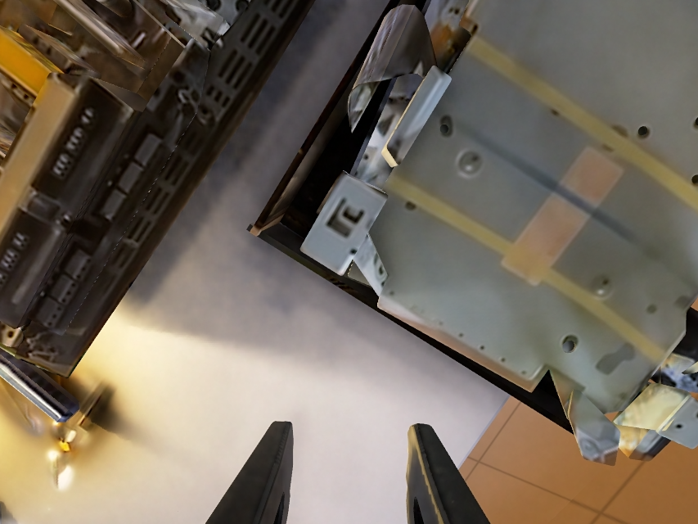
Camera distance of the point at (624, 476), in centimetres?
Around 102.9 cm.

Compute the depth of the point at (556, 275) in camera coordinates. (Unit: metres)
0.142 m from the camera.

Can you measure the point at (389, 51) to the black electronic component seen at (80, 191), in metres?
Close to 0.115 m.

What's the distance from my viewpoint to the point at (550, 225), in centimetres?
Looks like 13.8 cm.

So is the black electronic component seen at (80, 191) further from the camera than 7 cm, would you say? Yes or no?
yes

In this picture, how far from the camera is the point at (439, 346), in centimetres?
Depth: 15.9 cm.

